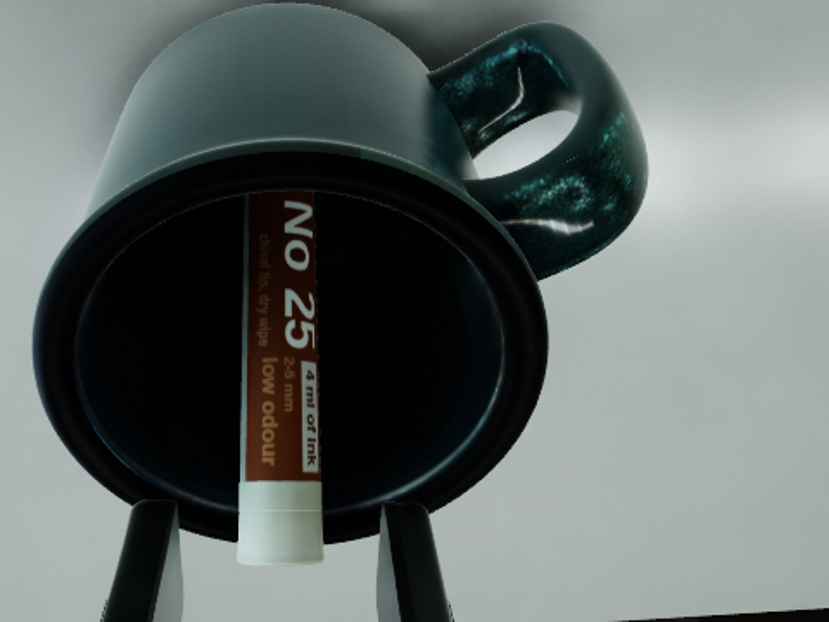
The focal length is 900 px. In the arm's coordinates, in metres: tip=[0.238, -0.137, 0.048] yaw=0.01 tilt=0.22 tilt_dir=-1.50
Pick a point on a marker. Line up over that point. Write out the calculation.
Marker: at (280, 398)
Where the gripper would land: (278, 291)
Gap right in the picture: about 0.000 m
Gap up in the picture: about -0.016 m
Picture right, in the arm's axes = (cos(yaw), sin(yaw)) = (cos(0.01), sin(0.01)) = (1.000, 0.010)
Picture up, in the arm's axes = (-sin(yaw), cos(yaw)) = (-0.010, 1.000)
Move = gap right * picture right + gap up * picture up = 0.000 * (1.000, 0.010) + (-0.016) * (-0.010, 1.000) = (0.000, -0.016) m
New position = tip + move = (0.238, -0.137) + (0.000, -0.016) = (0.238, -0.153) m
Distance to move = sqrt(0.000^2 + (-0.016)^2) = 0.016 m
Lined up before the move (within 0.02 m)? 0.016 < 0.02, so yes
